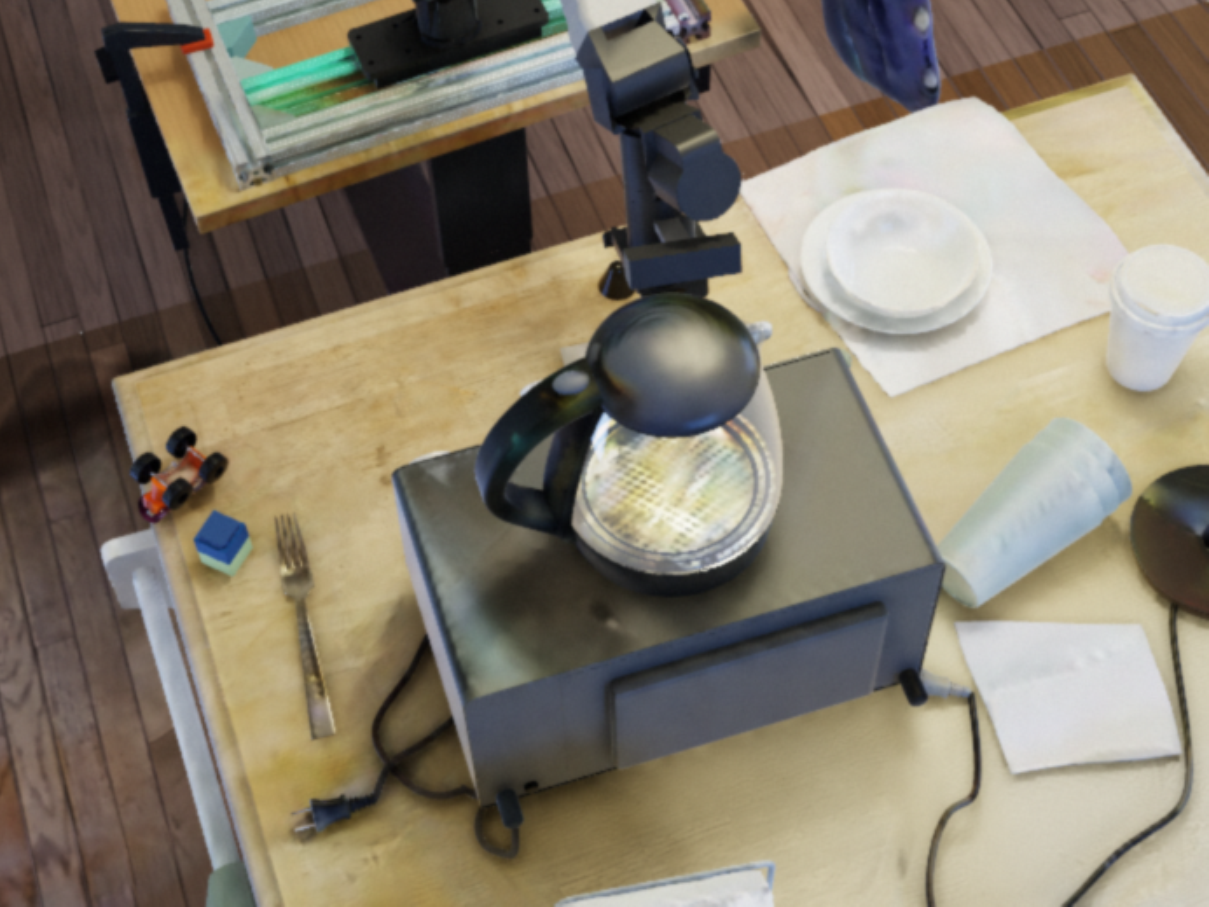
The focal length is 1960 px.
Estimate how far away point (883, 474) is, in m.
1.438
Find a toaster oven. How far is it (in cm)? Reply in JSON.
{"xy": [862, 556], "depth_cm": 139.9}
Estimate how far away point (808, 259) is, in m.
1.792
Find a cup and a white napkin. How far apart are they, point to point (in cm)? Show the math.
Cup: pixel (1089, 463), depth ≈ 157.5 cm
White napkin: pixel (1059, 668), depth ≈ 156.2 cm
Difference across the image ≈ 16.5 cm
Depth difference = 157.5 − 156.2 = 1.3 cm
Distance = √(difference across the image² + depth difference²) = √(16.5² + 1.3²) = 16.6 cm
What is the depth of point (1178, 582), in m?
1.592
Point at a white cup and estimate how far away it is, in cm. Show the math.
Pixel: (1160, 355)
Opposite edges: (1108, 343), (1178, 365)
Span in the image = √((1178 − 1108)² + (365 − 343)²) = 73 px
Real span ≈ 6.1 cm
Depth = focal length × real span / span in the image = 1960 × 6.1 / 73 = 163.8 cm
